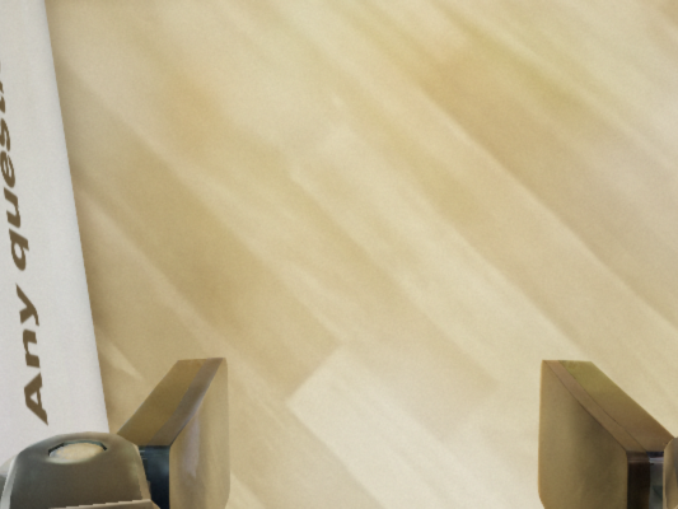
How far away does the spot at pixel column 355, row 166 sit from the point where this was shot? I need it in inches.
11.4 inches.
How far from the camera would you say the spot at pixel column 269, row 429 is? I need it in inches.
10.8 inches.
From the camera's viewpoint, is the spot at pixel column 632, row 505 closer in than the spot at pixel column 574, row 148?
Yes.
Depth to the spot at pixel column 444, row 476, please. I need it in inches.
10.5 inches.
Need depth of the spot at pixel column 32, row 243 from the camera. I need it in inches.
9.4 inches.
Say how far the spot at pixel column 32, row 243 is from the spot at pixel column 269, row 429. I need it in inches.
3.7 inches.
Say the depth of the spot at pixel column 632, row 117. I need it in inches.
11.4 inches.
